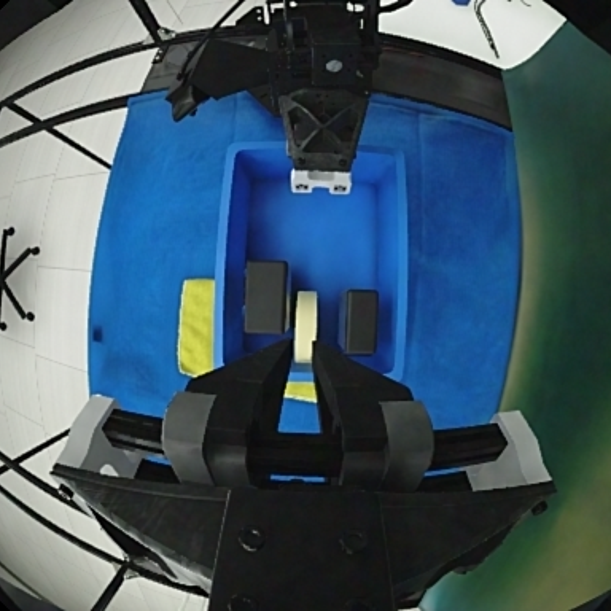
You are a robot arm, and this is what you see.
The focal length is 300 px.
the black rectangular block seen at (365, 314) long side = 5.9 cm.
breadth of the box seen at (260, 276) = 4.1 cm.
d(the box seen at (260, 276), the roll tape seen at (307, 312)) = 5.6 cm.
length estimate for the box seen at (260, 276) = 6.9 cm.
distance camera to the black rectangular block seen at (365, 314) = 26.5 cm.
